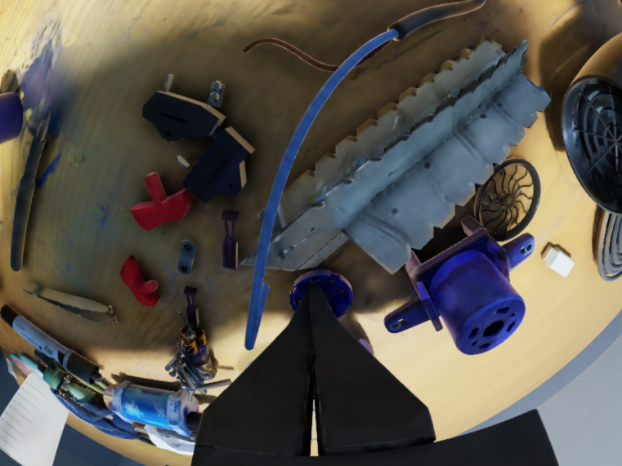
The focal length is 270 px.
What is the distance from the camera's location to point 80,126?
0.081 metres

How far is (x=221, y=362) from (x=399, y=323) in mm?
113

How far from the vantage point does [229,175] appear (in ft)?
0.282

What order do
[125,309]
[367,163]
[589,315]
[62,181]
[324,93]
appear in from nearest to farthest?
1. [324,93]
2. [367,163]
3. [62,181]
4. [125,309]
5. [589,315]

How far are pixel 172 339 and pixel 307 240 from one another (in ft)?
0.393

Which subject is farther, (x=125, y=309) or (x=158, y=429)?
(x=158, y=429)

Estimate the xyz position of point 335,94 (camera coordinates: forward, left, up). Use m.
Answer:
(0.082, -0.008, 0.046)

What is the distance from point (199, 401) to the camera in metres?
0.181

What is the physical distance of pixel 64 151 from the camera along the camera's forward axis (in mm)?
85

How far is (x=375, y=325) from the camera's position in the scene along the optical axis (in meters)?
0.133

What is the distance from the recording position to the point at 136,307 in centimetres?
12.8

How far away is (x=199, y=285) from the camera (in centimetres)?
11.9

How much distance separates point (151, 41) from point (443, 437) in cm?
44.9

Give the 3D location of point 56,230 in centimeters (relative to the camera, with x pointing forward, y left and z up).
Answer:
(10.4, 14.2, 0.1)

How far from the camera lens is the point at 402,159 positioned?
72 mm

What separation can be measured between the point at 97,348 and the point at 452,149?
0.256 metres

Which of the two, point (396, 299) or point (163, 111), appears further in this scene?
point (396, 299)
